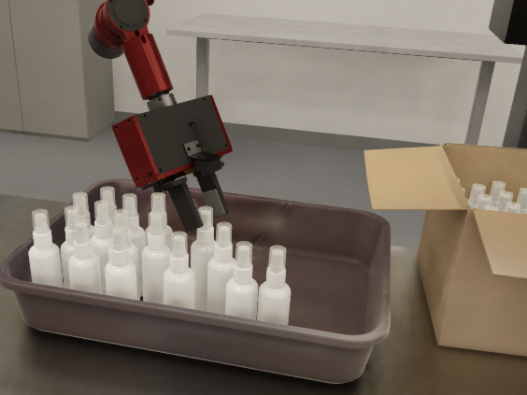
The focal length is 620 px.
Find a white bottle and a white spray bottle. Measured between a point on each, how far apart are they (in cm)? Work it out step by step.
White bottle: at (277, 287), depth ≈ 73.6 cm
White spray bottle: at (177, 287), depth ≈ 75.7 cm
Gap in the image plane ≈ 12.2 cm
Depth gap = 75.7 - 73.6 = 2.1 cm
Distance = sqrt(gap in the image plane^2 + depth gap^2) = sqrt(12.2^2 + 2.1^2) = 12.4 cm
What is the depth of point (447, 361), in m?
0.803
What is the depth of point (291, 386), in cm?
74.7
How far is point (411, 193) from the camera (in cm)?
79.3
